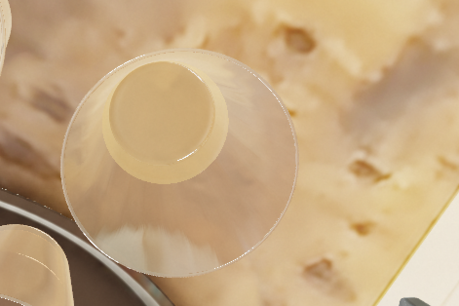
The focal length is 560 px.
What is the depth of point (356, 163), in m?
0.276
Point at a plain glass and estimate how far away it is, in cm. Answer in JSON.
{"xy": [211, 167], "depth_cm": 24.2}
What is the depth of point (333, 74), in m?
0.265
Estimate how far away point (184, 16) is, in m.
0.254
